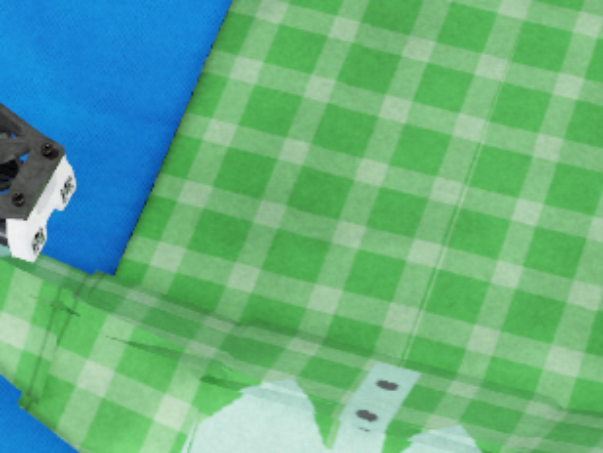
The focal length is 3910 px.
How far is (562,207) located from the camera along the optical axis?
1973 mm

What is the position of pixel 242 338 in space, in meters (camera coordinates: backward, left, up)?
(-1.921, 0.029, -0.055)

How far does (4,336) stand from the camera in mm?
1865

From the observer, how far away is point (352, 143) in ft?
6.563

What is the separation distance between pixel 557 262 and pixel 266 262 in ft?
0.478

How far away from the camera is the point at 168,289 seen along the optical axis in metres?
1.955

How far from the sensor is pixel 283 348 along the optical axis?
1918 mm

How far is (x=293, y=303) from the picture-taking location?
1.949 meters

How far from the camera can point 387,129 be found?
2004mm

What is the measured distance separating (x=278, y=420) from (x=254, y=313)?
90mm

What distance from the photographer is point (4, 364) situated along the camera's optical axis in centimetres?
186.1

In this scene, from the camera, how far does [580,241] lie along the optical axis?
1.962 meters

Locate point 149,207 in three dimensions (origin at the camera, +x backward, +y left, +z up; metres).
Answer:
(-1.983, 0.077, 0.009)

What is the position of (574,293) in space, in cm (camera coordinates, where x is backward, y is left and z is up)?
(-194.5, -13.6, -3.4)
